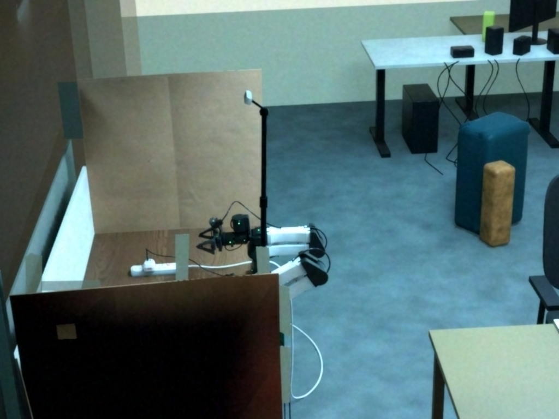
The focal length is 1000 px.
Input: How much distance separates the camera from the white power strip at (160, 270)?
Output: around 438 centimeters
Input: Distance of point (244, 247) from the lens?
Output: around 460 centimeters
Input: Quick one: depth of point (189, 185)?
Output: around 470 centimeters
